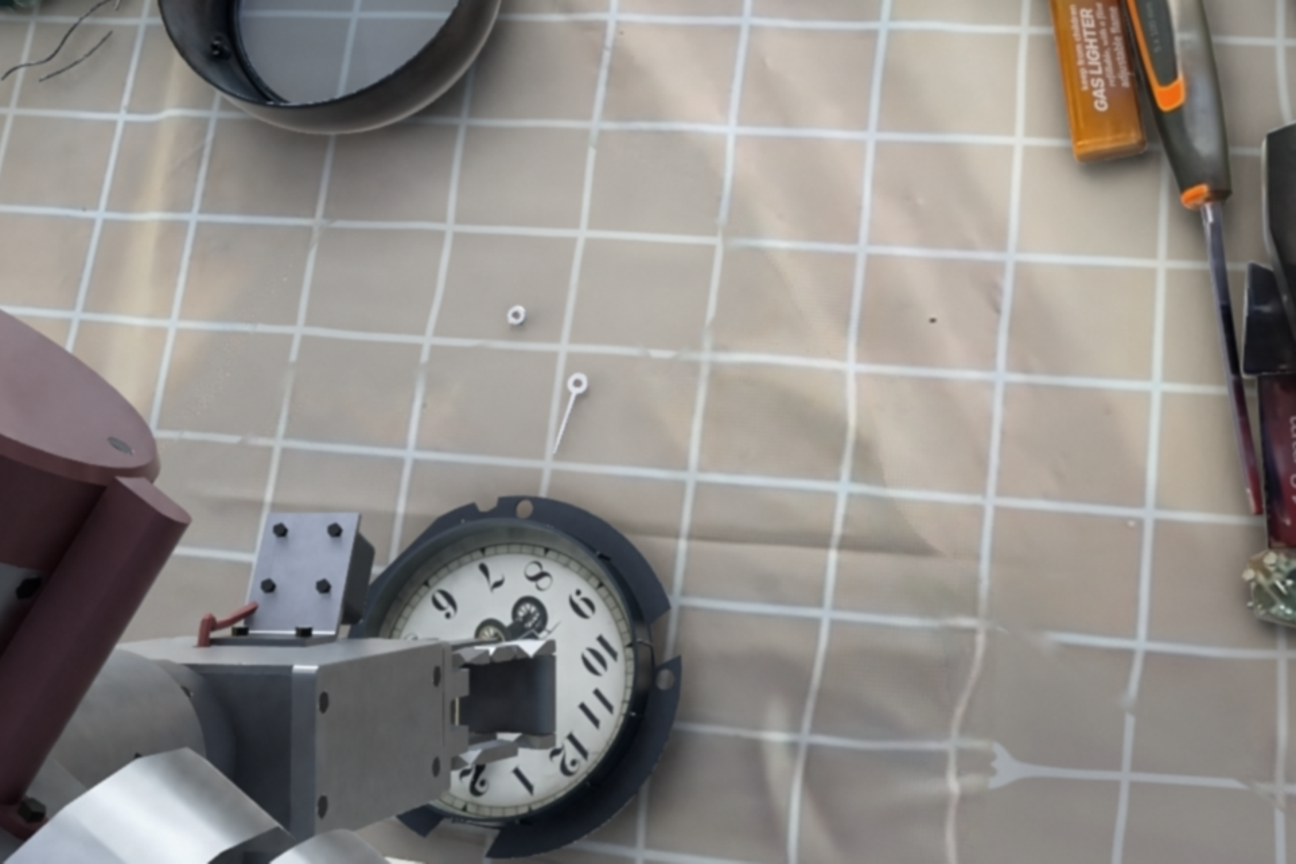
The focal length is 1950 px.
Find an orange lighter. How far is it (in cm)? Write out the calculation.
Location: (1108, 132)
Edges: (1056, 44), (1126, 30)
Size in pixels = √((1126 − 1056)² + (44 − 30)²) = 71 px
Actual size ≈ 2.4 cm
Distance = focal length × actual size / size in pixels = 1950 × 2.4 / 71 = 65.9 cm
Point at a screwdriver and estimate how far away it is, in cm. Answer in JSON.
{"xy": [1197, 93], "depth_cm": 65.7}
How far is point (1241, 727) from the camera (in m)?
0.624
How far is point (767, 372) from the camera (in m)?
0.696
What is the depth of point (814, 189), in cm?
71.0
